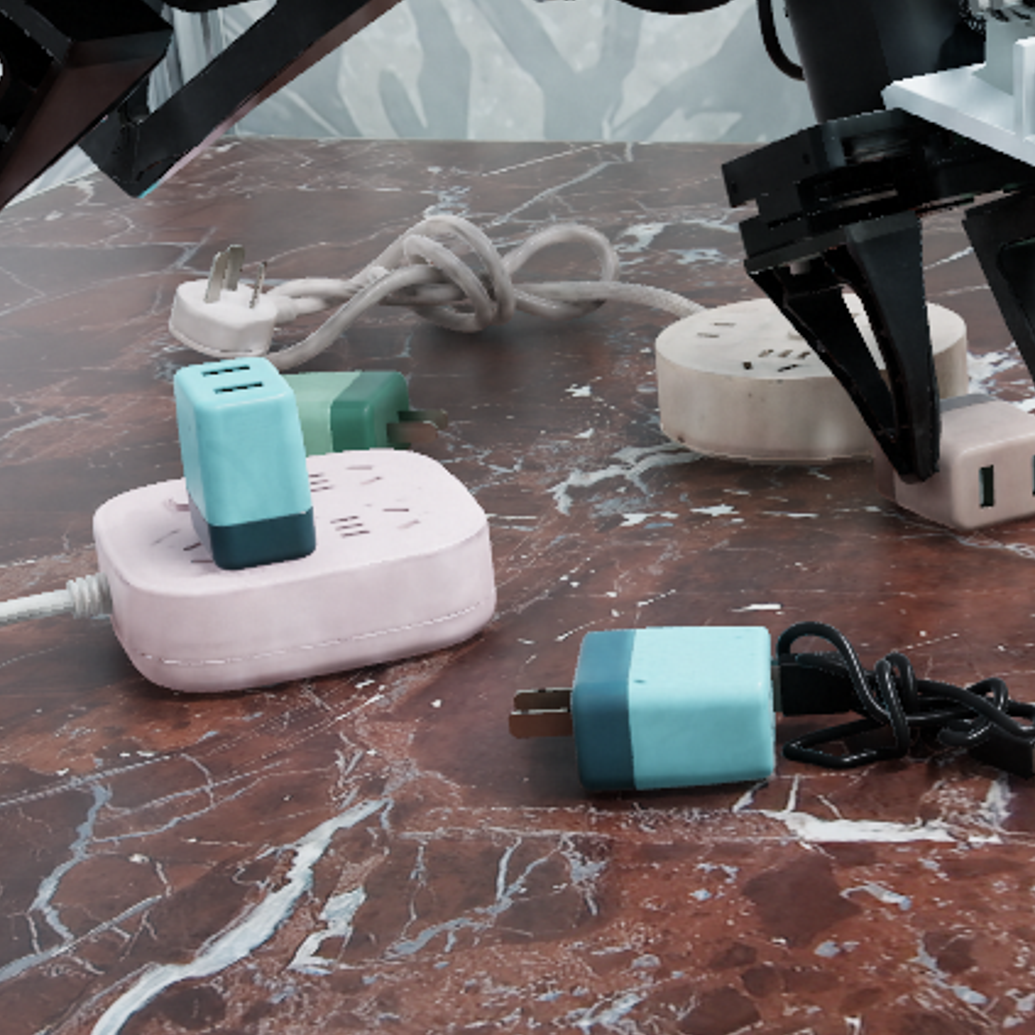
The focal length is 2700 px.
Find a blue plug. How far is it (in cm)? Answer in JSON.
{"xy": [241, 524], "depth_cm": 68.0}
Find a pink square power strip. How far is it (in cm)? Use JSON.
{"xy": [426, 551], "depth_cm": 69.5}
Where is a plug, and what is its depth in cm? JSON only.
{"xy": [989, 446], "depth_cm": 76.3}
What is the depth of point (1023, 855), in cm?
58.1
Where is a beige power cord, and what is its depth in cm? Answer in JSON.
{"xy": [419, 287], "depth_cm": 98.0}
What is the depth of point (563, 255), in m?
1.113
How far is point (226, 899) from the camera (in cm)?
58.3
